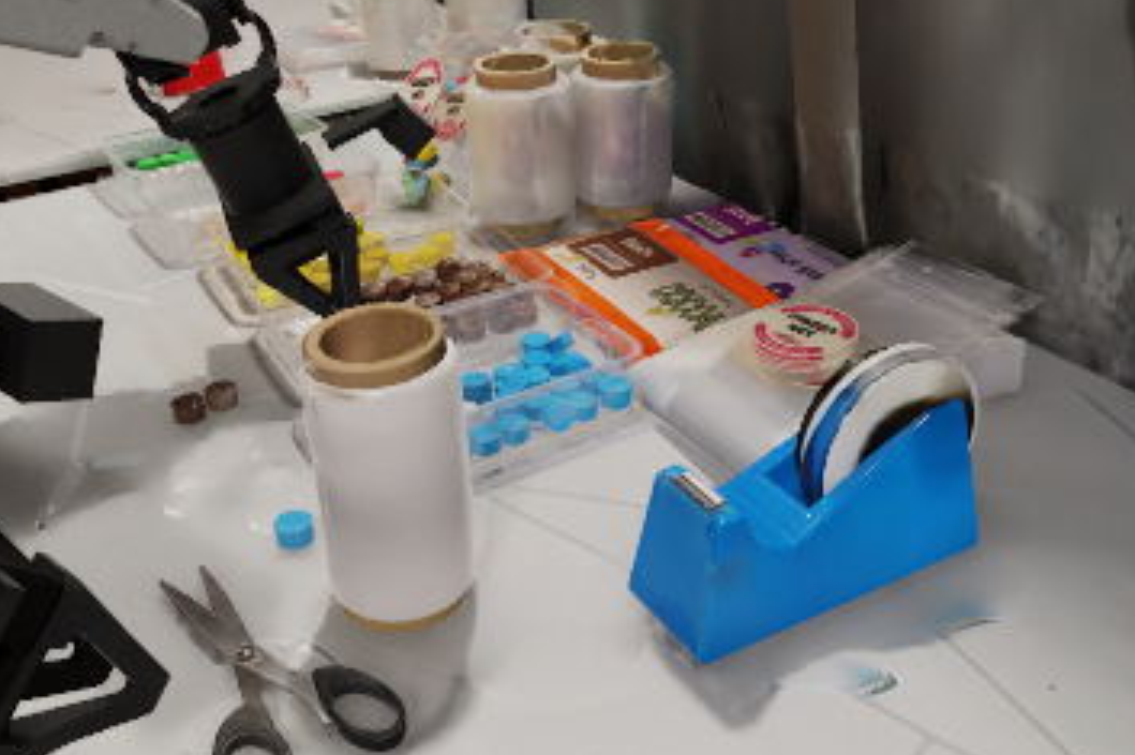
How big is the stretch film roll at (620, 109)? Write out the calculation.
True size ≈ 13.7 cm
Edges: (620, 42), (620, 221)
Size in pixels = 221 − 42 = 179 px
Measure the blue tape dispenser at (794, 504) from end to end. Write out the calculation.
True size ≈ 17.4 cm
Edges: (630, 577), (977, 423)
Size in pixels = √((977 − 630)² + (577 − 423)²) = 380 px
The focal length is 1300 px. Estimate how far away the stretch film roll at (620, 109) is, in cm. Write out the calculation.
Distance from the camera = focal length × true size / size in pixels = 1300 × 13.7 / 179 = 99.5 cm
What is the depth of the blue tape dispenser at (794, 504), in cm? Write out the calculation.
Distance from the camera = focal length × true size / size in pixels = 1300 × 17.4 / 380 = 59.5 cm
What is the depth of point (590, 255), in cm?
90.6
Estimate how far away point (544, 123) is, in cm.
93.5
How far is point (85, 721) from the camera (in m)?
0.40
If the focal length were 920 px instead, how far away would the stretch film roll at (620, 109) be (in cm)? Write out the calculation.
Distance from the camera = focal length × true size / size in pixels = 920 × 13.7 / 179 = 70.4 cm
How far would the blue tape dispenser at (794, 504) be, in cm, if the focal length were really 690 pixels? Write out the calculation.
Distance from the camera = focal length × true size / size in pixels = 690 × 17.4 / 380 = 31.6 cm
